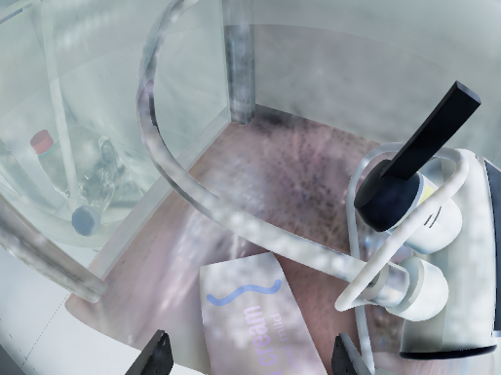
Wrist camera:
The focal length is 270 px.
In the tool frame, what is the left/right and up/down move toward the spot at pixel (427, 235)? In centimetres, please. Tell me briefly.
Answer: Move 10 centimetres right and 6 centimetres up.
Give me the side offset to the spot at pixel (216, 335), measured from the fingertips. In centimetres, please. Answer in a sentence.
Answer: The sideways correction needed to align the end effector with the spot at pixel (216, 335) is 2 centimetres left.
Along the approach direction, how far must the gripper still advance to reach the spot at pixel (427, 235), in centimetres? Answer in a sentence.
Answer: The gripper's remaining advance to be level with the spot at pixel (427, 235) is 1 centimetre.
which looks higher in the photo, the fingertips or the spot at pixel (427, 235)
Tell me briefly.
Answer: The spot at pixel (427, 235) is higher in the photo.
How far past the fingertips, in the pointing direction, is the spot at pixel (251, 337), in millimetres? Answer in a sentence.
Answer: The fingertips would draw level with the spot at pixel (251, 337) after a forward move of 14 millimetres.
